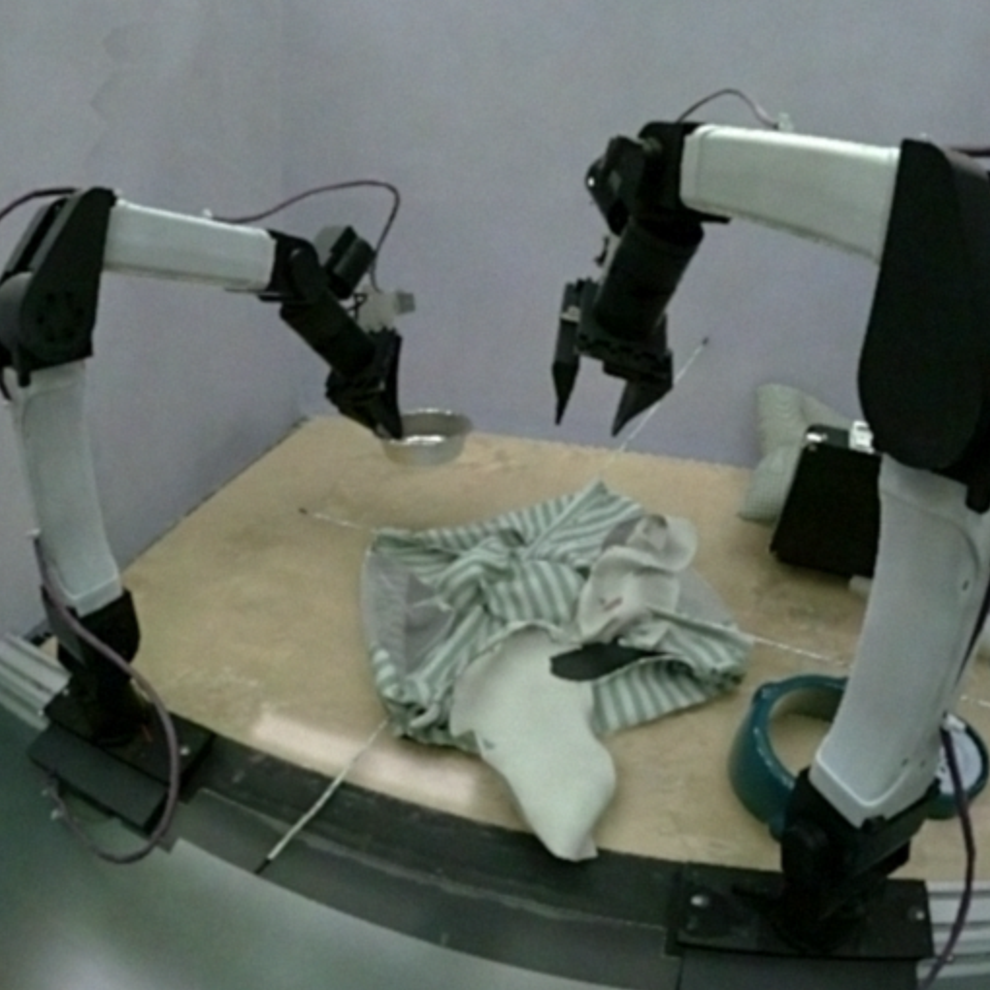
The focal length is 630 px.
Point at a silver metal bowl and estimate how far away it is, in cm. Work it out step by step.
Pixel: (422, 439)
Edge pixels: (376, 438), (465, 438)
Apparent span = 465 - 376 = 89 px
Actual span: about 9.8 cm
Depth = focal length * actual span / apparent span = 630 * 9.8 / 89 = 69.4 cm
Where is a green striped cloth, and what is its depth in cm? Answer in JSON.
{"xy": [521, 606], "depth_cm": 62.4}
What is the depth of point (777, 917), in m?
0.347
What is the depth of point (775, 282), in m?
0.872
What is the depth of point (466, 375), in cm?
107.8
